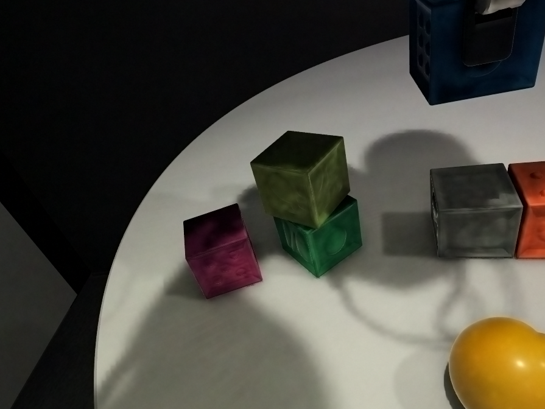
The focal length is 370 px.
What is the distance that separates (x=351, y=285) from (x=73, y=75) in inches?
40.94

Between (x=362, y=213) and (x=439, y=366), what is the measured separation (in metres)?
0.164

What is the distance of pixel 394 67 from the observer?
66.6 centimetres

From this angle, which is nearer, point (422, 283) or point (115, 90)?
point (422, 283)

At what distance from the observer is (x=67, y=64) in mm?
1006

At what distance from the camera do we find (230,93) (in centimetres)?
103.2

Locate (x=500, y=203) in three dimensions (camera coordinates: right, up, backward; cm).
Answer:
(16.4, 0.1, -27.6)

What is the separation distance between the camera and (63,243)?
1.442 metres

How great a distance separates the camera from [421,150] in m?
0.442

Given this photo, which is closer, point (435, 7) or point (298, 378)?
point (435, 7)

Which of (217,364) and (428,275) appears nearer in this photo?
(217,364)

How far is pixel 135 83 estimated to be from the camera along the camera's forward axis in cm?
102.8

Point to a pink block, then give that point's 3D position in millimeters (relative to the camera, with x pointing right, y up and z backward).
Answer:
(215,266), at (-49, -53, -317)

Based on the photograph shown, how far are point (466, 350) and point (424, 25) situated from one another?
18.1cm

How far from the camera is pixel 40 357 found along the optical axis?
4.151ft

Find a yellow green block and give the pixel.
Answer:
[305,194]

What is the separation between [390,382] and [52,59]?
114.1 centimetres

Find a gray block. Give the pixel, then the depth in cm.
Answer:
(465,207), 27.8 cm

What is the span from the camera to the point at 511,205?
0.880 ft

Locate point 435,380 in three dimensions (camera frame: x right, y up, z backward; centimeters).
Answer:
(10.2, -11.1, -23.9)
